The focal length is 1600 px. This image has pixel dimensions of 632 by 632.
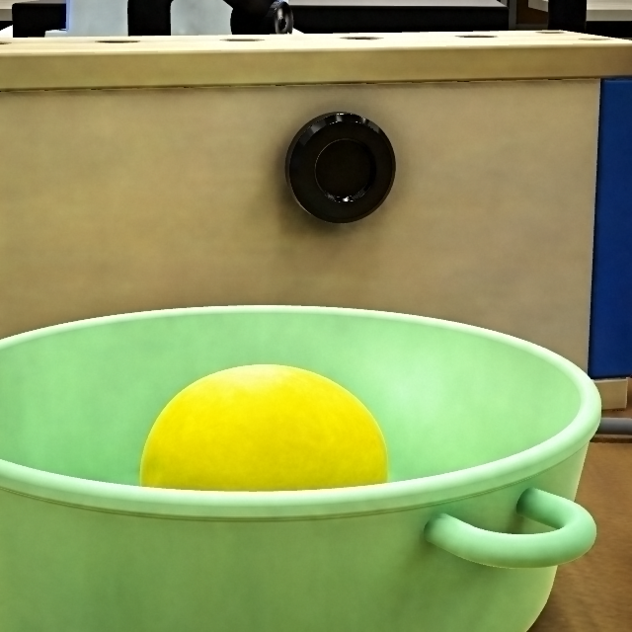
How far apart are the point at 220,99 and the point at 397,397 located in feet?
0.355

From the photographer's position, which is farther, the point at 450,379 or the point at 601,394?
the point at 601,394

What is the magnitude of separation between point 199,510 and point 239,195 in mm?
202

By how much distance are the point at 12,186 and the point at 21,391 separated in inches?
3.22

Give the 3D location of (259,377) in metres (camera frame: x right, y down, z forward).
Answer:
(-0.013, 0.014, 0.369)

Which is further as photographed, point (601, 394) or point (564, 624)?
point (601, 394)

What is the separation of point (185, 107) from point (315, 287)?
70mm

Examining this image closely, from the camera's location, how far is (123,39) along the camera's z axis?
1.693 ft

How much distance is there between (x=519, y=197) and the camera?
1.662 ft

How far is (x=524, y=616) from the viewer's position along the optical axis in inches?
13.45

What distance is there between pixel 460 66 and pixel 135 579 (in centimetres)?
23.8

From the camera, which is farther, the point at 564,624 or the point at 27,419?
the point at 27,419

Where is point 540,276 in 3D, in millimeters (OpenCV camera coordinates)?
(72, -13, 515)

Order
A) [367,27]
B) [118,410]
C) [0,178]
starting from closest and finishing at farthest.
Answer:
[118,410] < [0,178] < [367,27]

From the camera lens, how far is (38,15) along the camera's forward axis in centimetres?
154.4

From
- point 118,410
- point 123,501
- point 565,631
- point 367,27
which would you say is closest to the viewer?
point 123,501

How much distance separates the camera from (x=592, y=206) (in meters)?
0.514

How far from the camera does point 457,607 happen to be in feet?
1.049

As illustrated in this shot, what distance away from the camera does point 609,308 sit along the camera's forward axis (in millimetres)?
522

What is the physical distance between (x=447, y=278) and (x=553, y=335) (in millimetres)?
42

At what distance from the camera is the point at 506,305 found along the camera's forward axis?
1.686ft

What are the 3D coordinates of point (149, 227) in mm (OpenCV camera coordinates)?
(-50, -26, 478)

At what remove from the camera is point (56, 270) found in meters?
0.473
